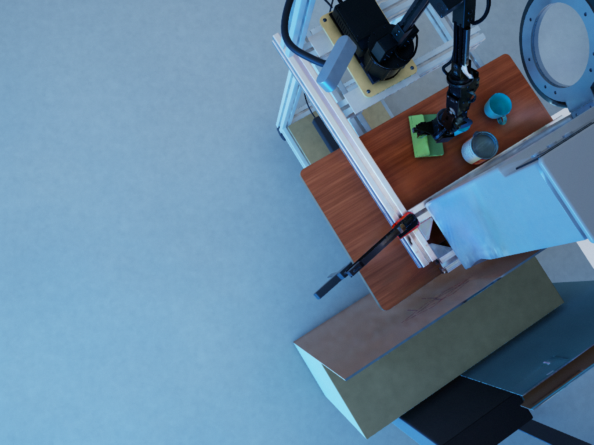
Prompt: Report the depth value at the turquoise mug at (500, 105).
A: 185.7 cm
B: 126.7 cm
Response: B

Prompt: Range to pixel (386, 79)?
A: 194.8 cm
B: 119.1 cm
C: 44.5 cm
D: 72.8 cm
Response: B

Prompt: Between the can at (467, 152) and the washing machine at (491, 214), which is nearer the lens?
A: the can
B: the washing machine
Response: B

